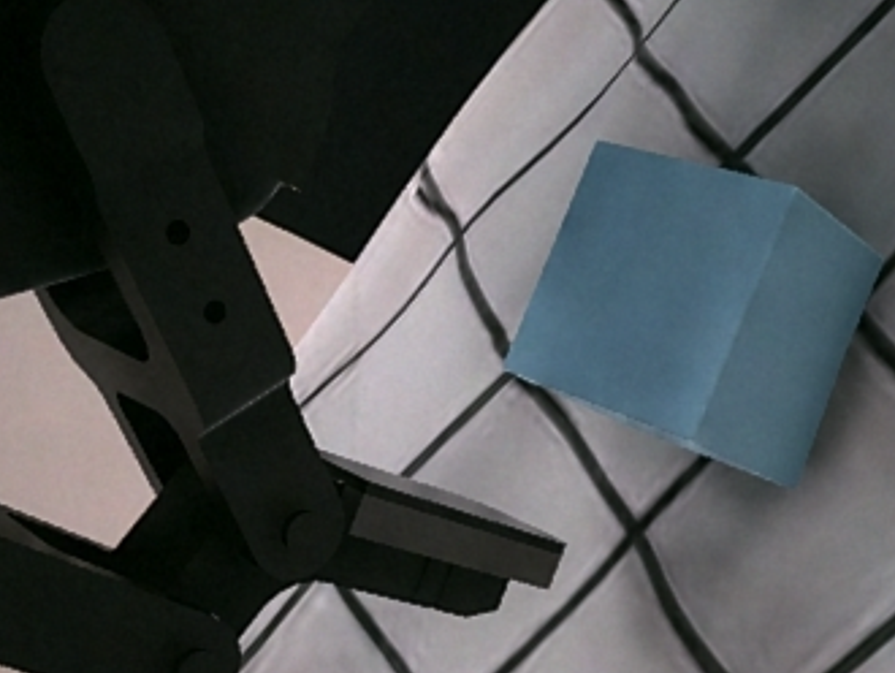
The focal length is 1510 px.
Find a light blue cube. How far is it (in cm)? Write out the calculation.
Pixel: (665, 270)
Edge pixels: (553, 244), (843, 357)
Span in the image = sqrt((843 - 553)^2 + (357 - 244)^2) = 311 px
Physical span: about 4.3 cm
Distance = focal length * physical span / span in the image = 1510 * 4.3 / 311 = 20.9 cm
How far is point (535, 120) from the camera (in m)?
0.275
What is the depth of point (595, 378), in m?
0.202
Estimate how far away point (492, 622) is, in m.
0.242
